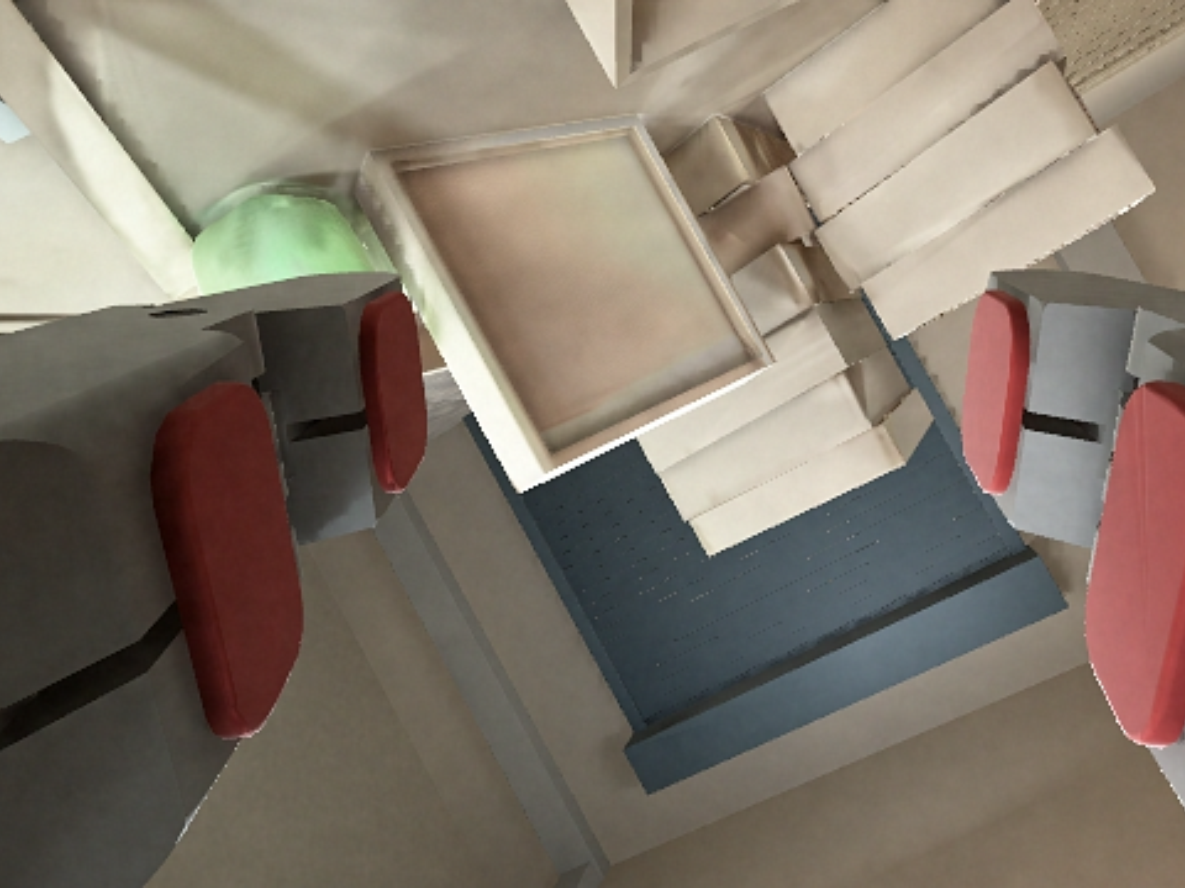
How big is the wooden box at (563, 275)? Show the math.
Physical size ≈ 20.6 cm
Endpoints: (487, 135), (648, 431)
Apparent size = √((648 - 487)² + (431 - 135)²) = 337 px
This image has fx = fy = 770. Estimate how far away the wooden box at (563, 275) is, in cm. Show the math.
Distance from the camera = focal length × physical size / apparent size = 770 × 20.6 / 337 = 47.1 cm
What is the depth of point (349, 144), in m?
0.405
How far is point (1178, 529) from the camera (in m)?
0.061
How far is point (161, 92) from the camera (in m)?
0.310
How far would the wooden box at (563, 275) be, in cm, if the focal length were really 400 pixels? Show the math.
Distance from the camera = focal length × physical size / apparent size = 400 × 20.6 / 337 = 24.5 cm
